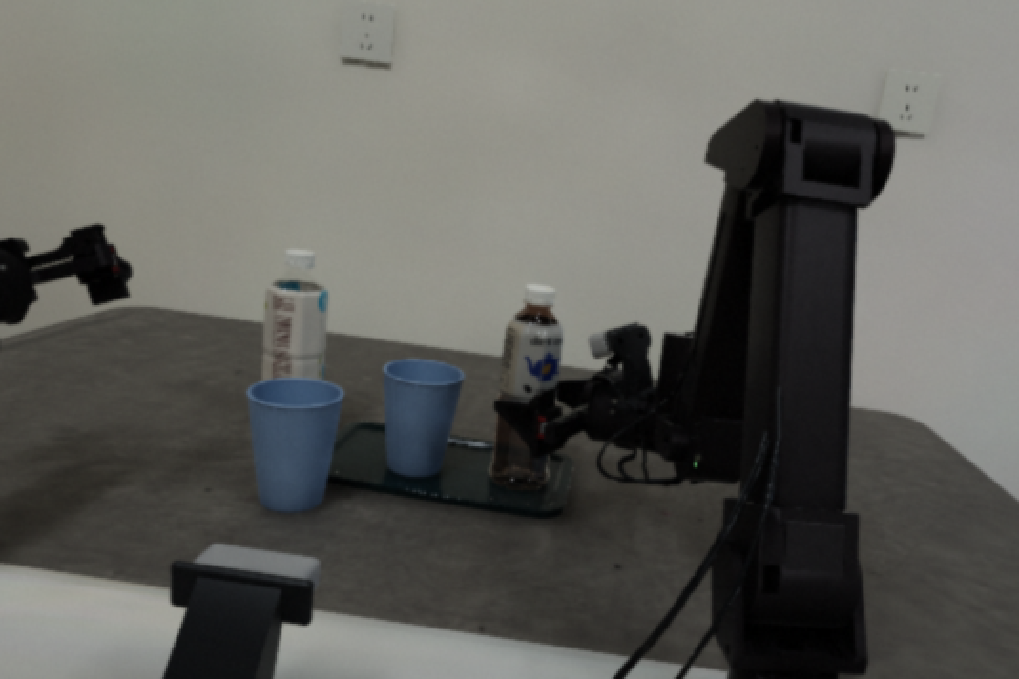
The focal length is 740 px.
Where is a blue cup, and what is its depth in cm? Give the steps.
Location: (300, 483)
Edges: (294, 377), (294, 513)
Apparent size = 513 - 377 = 136 px
Actual size ≈ 12.6 cm
Depth = focal length * actual size / apparent size = 740 * 12.6 / 136 = 68.6 cm
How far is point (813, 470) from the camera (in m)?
0.432
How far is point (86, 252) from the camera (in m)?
0.578
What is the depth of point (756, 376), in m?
0.460
